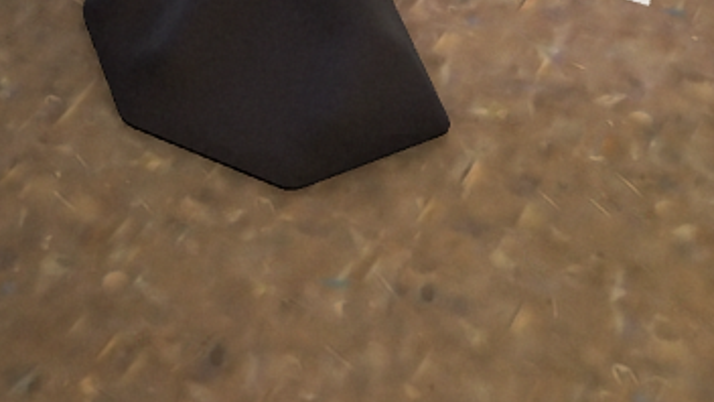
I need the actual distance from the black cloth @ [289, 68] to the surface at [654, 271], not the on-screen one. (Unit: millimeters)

Approx. 156 millimetres.

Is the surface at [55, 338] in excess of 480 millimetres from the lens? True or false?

False.

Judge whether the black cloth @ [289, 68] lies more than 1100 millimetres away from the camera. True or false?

False.

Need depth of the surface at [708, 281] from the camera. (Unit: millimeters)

Approx. 411 millimetres.

